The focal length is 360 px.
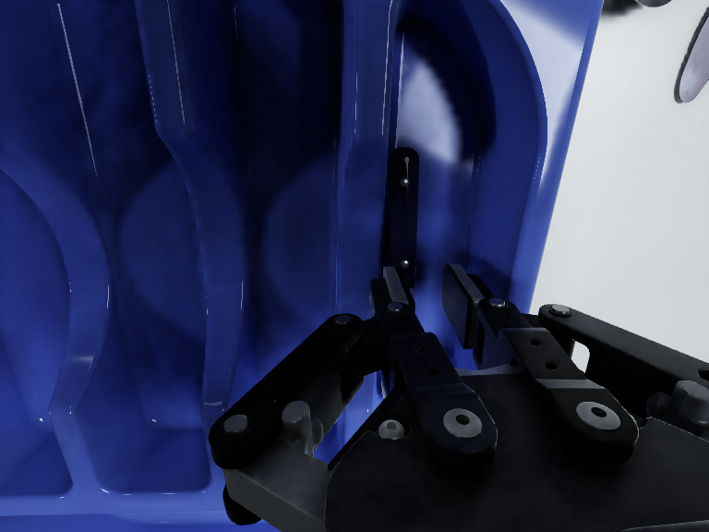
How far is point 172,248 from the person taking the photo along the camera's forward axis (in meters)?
0.18

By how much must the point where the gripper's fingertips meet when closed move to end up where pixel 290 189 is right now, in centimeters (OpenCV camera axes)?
(-6.1, -4.5, 0.5)

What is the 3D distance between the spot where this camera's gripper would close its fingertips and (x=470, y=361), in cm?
5.4

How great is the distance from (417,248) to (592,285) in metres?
0.10

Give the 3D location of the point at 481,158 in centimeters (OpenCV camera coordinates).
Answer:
(6.0, -5.1, 17.0)

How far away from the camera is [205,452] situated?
207mm

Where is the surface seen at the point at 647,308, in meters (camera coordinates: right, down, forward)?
(0.168, 0.025, 0.207)

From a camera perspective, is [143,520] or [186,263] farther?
[143,520]

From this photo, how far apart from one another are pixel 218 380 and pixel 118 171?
0.355 feet

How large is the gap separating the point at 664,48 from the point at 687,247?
0.10m

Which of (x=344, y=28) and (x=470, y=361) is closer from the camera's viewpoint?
(x=344, y=28)

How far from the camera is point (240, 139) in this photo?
0.16 metres

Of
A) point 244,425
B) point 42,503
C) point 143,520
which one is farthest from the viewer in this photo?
point 143,520

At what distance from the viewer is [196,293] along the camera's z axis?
19.1 cm

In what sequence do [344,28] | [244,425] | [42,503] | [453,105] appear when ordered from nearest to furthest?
[244,425] → [344,28] → [453,105] → [42,503]

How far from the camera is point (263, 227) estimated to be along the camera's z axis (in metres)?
0.18

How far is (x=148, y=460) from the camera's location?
0.660 feet

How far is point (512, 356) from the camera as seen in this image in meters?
0.09

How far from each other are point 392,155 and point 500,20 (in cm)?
6.2

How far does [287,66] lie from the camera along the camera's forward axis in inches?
6.07

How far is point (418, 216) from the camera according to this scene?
0.18m

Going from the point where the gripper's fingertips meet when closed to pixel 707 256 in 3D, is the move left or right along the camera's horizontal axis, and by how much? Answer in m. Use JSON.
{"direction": "right", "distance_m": 0.162}

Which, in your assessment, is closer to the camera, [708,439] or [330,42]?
[708,439]

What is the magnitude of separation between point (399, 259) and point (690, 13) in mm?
162

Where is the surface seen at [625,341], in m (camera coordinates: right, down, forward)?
(0.076, 0.021, 0.102)

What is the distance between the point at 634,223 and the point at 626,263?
23 millimetres

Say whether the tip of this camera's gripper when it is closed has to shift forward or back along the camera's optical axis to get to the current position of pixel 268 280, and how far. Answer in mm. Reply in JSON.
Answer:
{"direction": "forward", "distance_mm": 22}
